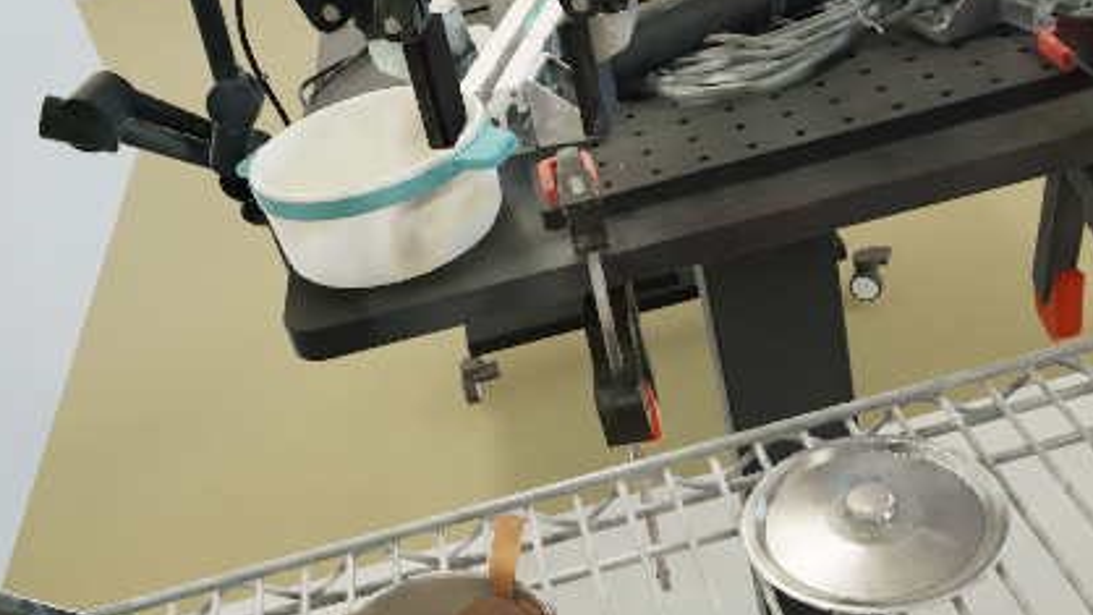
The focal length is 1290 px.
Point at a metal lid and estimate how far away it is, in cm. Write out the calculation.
Location: (864, 545)
Edges: (739, 524), (1011, 524)
Size in pixels = 1011 − 739 = 272 px
Real size ≈ 9.8 cm
Distance from the camera = focal length × real size ÷ size in pixels = 1290 × 9.8 ÷ 272 = 46.5 cm
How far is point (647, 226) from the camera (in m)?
0.645
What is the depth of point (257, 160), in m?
0.681
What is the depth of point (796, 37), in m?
0.720
